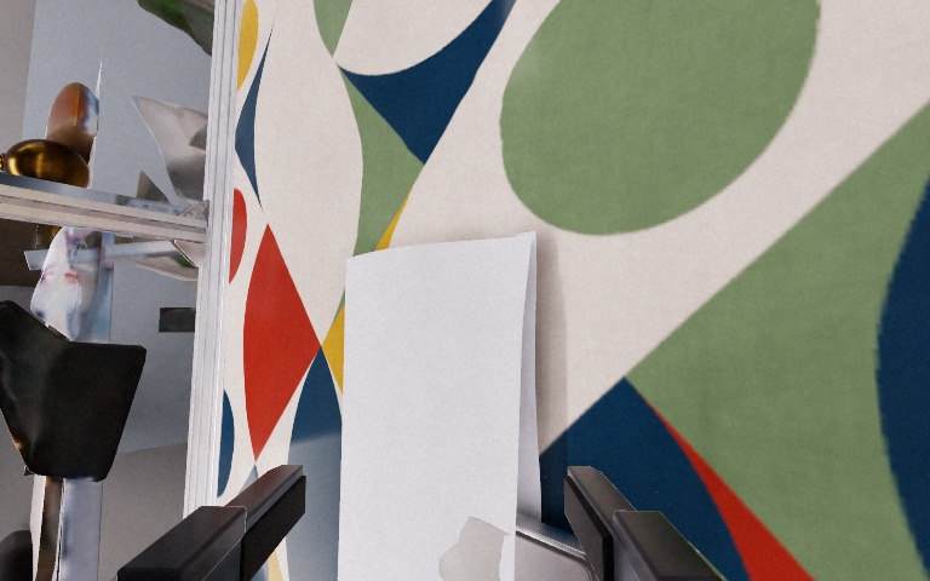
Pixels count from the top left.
Prompt: how far should the hand go to the side and up or down to be in front of the spot at pixel (641, 156)
Response: The move is 7.7 centimetres right and 11.7 centimetres up.

Prompt: Gripper pointing at the spot at pixel (447, 462) with under 3 centimetres of offset from its axis? True or false?
Response: True

Prompt: Suppose you drive the end effector forward by 3 centimetres. Would you still come up short of the spot at pixel (437, 524)? True or false?
Response: True

